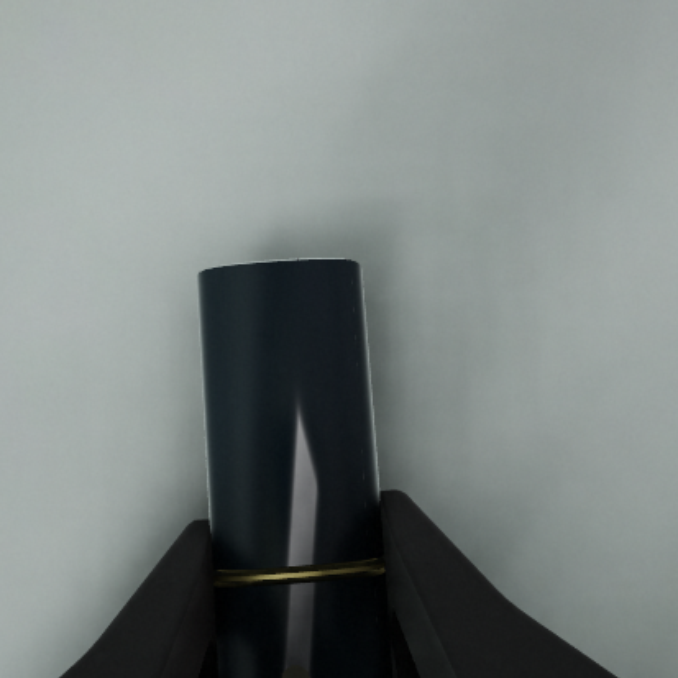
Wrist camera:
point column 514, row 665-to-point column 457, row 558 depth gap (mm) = 20
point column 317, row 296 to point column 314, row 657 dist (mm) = 41
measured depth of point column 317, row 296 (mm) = 103
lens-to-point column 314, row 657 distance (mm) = 97
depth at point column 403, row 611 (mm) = 88
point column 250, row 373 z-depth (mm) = 102
